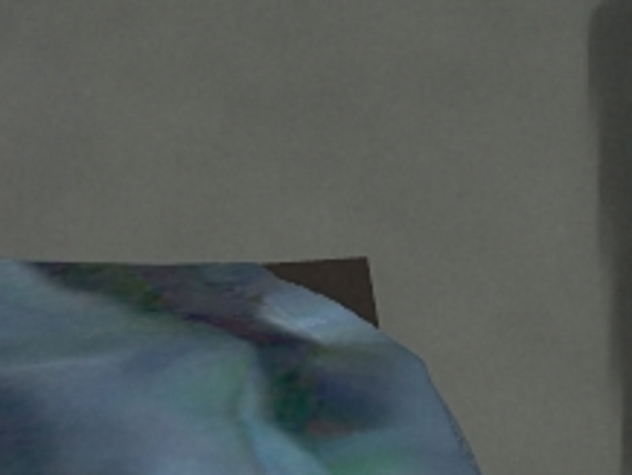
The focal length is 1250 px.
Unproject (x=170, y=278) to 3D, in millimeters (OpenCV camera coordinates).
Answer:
(-61, 17, 519)

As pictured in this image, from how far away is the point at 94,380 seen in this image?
45.3 centimetres

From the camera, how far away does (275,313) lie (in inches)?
19.00

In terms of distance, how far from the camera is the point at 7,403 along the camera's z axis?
45.6cm

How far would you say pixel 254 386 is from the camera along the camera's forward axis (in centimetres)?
44.5

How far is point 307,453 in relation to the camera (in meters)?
0.425

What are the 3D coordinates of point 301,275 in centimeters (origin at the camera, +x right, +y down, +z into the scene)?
(-0.7, 1.8, 60.3)

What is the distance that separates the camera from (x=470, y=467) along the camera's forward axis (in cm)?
42.6

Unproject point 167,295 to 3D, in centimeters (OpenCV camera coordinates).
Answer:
(-6.1, 2.4, 50.8)

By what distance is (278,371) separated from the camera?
0.448 m

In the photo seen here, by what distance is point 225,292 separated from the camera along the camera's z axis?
0.504 m

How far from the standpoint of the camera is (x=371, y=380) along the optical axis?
44.6cm
